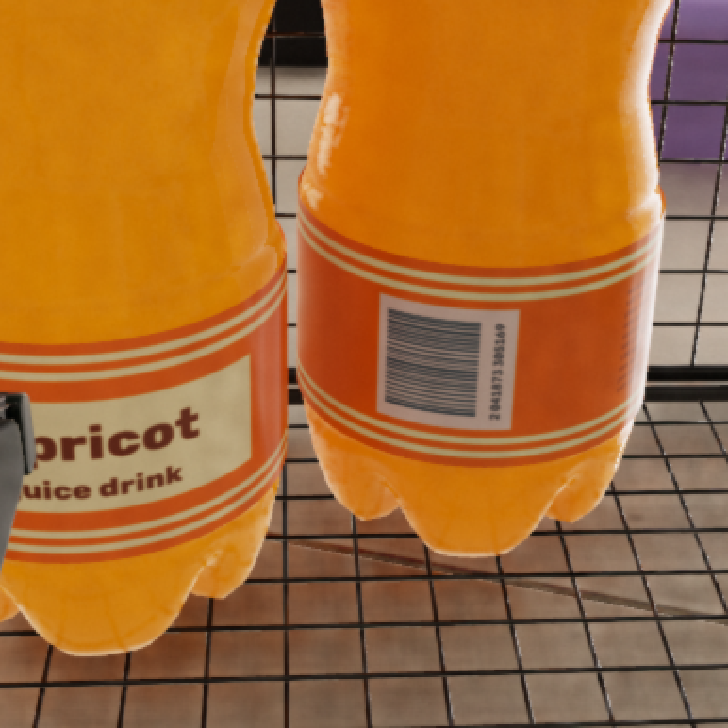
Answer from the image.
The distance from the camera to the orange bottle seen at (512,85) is 230 mm.
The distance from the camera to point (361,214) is 247 mm.
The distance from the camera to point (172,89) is 208 mm.
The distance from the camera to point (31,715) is 255 mm.
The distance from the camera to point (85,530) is 232 mm.
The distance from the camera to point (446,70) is 230 mm.
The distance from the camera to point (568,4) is 222 mm.
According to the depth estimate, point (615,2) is 225 mm from the camera.
